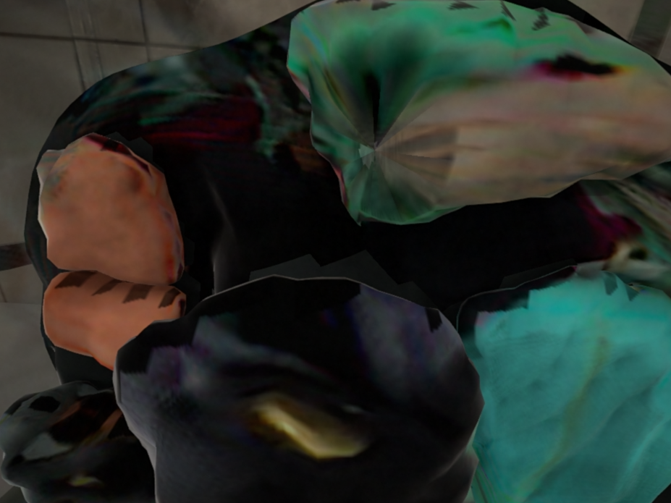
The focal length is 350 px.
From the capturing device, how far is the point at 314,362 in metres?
0.081

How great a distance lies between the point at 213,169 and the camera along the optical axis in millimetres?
187

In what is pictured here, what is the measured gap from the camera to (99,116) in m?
0.190

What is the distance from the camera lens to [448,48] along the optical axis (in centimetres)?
10.7

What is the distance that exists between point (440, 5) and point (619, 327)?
0.433 ft

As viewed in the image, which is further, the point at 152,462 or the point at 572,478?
the point at 572,478

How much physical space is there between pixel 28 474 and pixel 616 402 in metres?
0.281

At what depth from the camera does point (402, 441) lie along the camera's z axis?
3.51 inches

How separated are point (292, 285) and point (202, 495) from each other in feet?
0.206

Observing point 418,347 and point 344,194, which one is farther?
point 344,194

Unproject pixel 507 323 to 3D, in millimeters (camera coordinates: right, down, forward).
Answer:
(70, 29, 141)

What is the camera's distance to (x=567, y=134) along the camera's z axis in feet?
0.375

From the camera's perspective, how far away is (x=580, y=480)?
0.535 feet

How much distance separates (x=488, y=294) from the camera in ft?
0.478

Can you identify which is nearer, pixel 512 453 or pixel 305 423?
pixel 305 423

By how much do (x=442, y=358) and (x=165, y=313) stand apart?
0.159m

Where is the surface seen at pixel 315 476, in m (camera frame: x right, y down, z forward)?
(-0.005, 0.059, 0.092)
